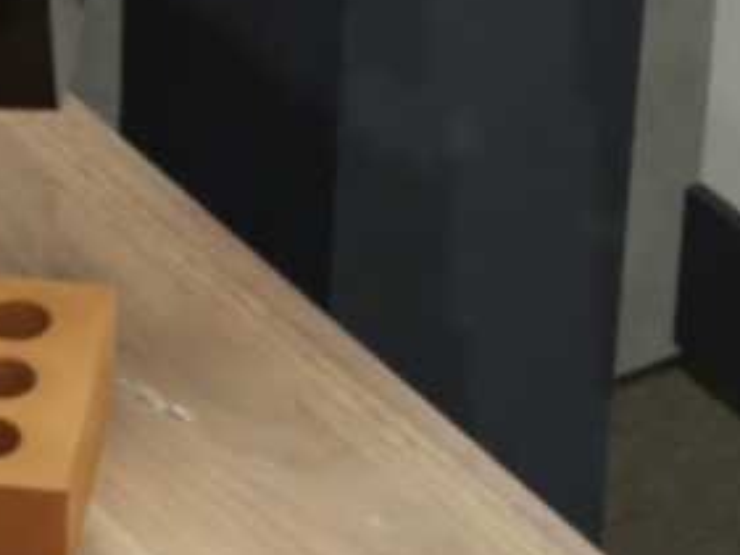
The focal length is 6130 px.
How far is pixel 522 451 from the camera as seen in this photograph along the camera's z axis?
7.801 ft

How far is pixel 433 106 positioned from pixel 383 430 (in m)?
0.505

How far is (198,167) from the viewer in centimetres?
231.9

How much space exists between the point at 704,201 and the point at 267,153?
992mm

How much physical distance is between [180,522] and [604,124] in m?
0.625

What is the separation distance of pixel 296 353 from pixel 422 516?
0.279 ft

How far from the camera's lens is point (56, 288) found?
5.708 feet

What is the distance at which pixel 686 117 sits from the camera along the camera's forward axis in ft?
10.577

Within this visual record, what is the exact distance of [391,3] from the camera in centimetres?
220.9

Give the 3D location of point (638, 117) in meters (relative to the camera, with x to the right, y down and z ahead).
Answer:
(0.140, -0.084, 3.202)

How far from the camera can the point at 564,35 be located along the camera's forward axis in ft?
7.457

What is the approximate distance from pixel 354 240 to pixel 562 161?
0.315 ft

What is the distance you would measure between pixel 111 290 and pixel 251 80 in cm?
53.2

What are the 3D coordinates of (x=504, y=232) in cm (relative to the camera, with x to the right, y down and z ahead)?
(5.0, -1.7, 230.8)

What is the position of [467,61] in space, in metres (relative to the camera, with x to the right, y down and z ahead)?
(0.036, -0.079, 2.248)

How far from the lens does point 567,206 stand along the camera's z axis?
2.322m

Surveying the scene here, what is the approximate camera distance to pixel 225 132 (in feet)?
7.526

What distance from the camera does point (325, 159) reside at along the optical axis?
2239mm
